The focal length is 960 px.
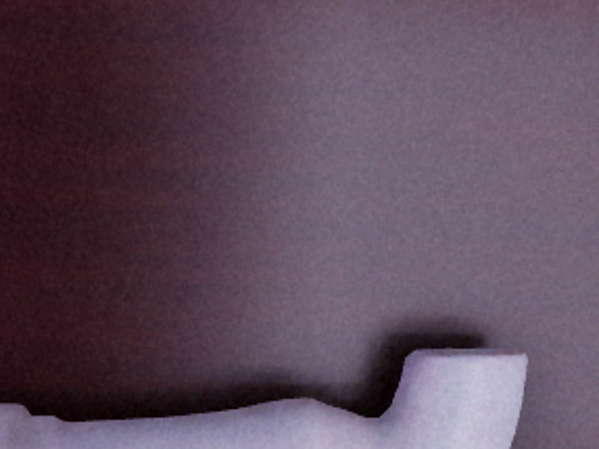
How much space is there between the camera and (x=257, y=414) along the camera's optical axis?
162 mm

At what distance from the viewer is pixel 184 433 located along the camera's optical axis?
0.527 feet

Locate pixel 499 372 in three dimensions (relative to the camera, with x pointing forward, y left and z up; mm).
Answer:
(159, -33, -24)

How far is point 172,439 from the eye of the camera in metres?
0.160

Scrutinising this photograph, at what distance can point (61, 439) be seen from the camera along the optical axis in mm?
161

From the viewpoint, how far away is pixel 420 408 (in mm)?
160

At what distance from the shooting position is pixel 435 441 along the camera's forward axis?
158 millimetres

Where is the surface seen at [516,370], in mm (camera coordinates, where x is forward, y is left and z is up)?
(161, -36, -24)

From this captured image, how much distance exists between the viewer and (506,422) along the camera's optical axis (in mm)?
160

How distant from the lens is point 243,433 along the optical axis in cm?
15.9

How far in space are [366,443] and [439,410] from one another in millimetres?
13

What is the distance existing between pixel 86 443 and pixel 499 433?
0.069 metres

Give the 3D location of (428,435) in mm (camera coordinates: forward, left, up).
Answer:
(158, -21, -34)

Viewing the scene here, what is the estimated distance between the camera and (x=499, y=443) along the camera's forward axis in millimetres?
160
